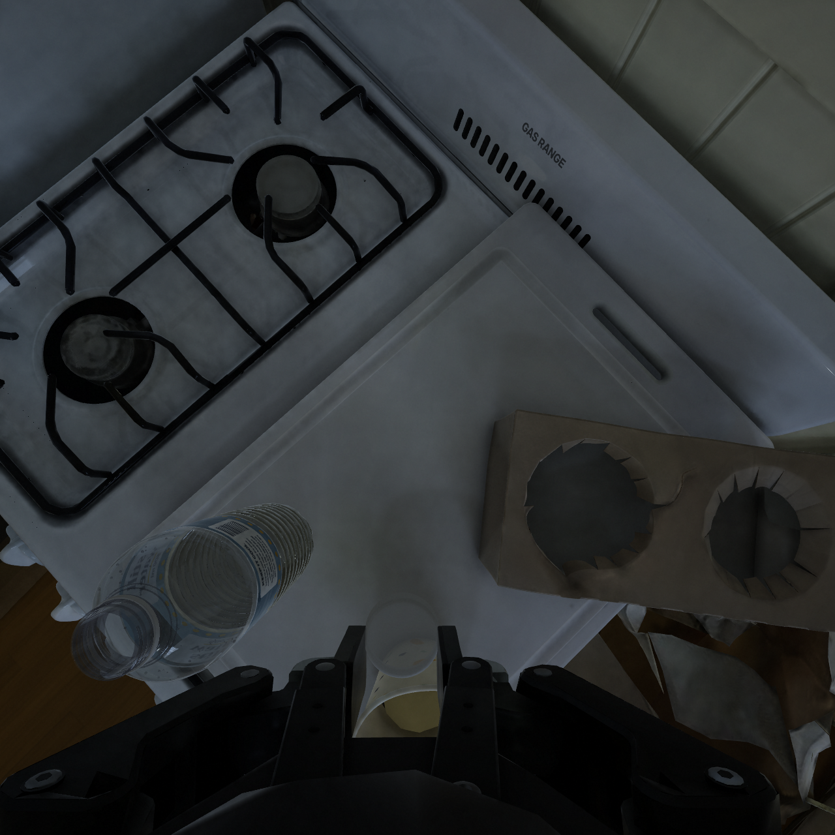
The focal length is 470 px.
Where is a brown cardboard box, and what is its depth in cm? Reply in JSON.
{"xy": [698, 517], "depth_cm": 29.3}
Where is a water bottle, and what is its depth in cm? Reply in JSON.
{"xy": [173, 616], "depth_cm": 18.3}
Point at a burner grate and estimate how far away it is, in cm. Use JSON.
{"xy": [22, 237], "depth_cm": 42.5}
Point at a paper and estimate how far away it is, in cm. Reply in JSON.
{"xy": [706, 698], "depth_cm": 51.2}
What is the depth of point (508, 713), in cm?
12.0
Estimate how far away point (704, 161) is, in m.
0.355
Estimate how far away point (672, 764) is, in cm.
8.7
